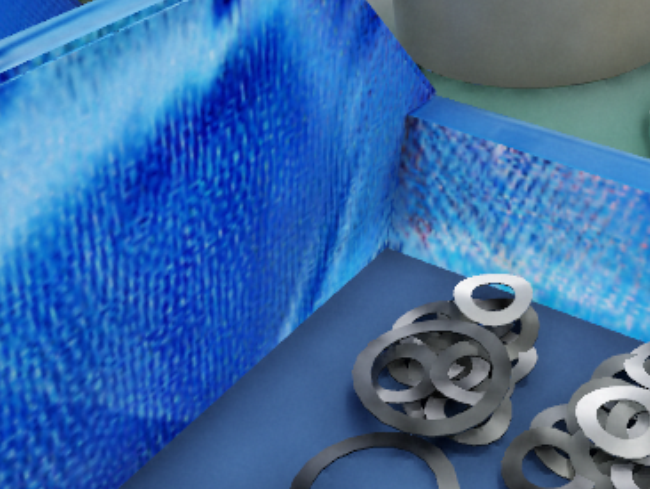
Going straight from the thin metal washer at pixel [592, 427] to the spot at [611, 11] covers 130 mm.
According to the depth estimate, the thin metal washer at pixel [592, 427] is 126 mm from the camera.
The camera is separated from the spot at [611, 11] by 217 mm.
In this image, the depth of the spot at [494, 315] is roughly 150 mm.
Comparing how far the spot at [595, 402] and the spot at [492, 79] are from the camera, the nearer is the spot at [595, 402].
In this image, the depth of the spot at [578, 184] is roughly 147 mm.
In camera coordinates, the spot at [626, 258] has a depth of 146 mm.
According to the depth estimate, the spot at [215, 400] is 152 mm from the camera.
